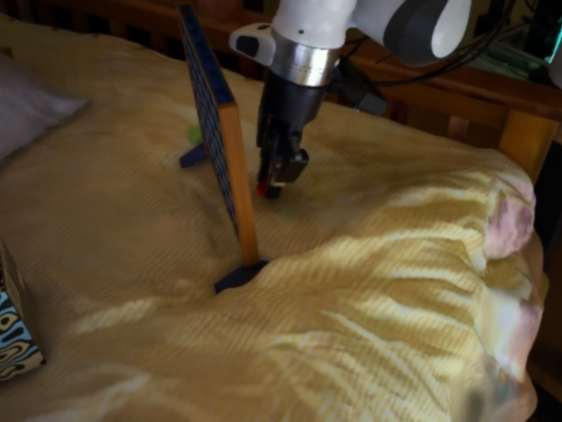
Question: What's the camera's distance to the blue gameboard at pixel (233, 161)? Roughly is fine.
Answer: ~0.58 m

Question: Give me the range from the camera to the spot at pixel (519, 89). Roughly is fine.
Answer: ~0.85 m

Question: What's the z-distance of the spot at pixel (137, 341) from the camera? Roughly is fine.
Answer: ~0.61 m

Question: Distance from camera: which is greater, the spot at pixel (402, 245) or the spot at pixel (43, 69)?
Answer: The spot at pixel (43, 69)

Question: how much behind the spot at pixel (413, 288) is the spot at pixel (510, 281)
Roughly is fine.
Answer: ~0.12 m

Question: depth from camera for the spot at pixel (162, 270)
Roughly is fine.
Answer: ~0.72 m

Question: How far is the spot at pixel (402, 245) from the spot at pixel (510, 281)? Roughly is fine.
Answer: ~0.21 m

